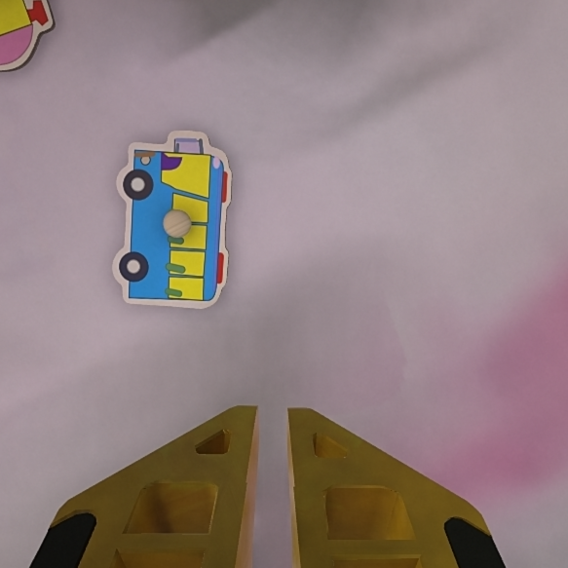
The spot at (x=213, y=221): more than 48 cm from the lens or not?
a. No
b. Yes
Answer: a
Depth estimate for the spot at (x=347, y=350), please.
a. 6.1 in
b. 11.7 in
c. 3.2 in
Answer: b
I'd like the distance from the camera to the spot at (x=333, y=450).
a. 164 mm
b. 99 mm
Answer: b
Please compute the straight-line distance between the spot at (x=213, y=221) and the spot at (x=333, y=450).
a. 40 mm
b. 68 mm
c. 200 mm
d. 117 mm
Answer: c
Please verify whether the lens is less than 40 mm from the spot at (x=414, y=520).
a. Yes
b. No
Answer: b
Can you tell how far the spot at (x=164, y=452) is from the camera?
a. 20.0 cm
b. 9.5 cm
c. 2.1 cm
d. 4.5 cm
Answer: b
